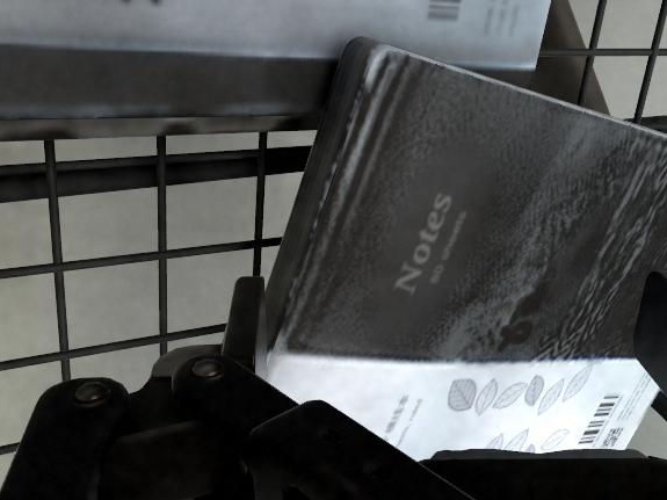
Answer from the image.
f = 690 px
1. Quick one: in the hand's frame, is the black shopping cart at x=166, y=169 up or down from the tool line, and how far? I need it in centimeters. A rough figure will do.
up by 2
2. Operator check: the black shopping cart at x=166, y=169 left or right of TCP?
left
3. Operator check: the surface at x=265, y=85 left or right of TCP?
left
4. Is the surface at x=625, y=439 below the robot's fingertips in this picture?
Yes
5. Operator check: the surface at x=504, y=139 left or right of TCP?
right
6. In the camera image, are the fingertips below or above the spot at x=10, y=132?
Below
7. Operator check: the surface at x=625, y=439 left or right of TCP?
right
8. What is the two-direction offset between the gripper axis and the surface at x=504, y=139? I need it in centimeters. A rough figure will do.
right by 2 and up by 3
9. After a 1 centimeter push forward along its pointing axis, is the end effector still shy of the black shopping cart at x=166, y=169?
Yes
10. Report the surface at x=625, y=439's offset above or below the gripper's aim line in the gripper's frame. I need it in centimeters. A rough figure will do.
down by 12
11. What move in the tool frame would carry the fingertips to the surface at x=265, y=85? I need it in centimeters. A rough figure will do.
left by 4, up by 5 and forward by 1
